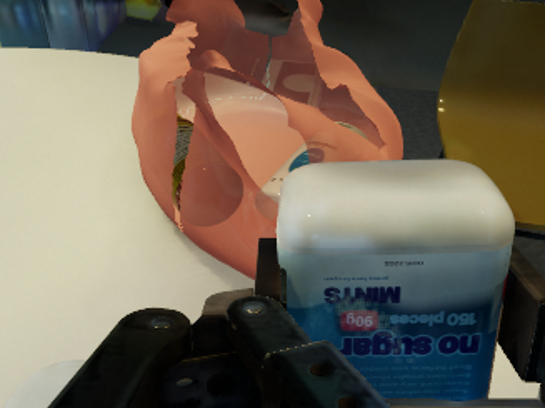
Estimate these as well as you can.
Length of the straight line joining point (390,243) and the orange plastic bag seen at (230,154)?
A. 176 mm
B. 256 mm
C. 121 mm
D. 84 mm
A. 176 mm
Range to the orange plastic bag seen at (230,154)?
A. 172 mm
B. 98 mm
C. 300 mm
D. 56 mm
C. 300 mm
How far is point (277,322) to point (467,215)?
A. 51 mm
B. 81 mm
A. 51 mm
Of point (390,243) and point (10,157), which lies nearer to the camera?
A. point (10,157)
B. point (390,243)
B. point (390,243)
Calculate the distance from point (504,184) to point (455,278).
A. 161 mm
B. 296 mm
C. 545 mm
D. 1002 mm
D. 1002 mm
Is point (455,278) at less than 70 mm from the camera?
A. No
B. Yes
A. No
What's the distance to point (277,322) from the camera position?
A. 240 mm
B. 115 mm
B. 115 mm
